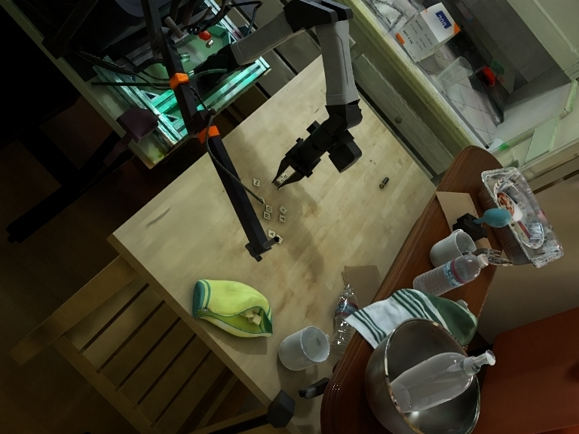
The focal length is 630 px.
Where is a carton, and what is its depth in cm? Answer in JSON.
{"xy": [440, 25], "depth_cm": 240.4}
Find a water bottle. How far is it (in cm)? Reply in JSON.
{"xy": [467, 270], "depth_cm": 145.8}
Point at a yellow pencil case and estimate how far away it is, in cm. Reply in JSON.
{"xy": [250, 316], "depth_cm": 137.8}
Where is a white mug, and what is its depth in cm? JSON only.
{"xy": [311, 345], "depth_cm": 143.7}
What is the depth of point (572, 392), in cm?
259.1
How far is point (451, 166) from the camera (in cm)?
199.4
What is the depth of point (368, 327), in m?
1.419
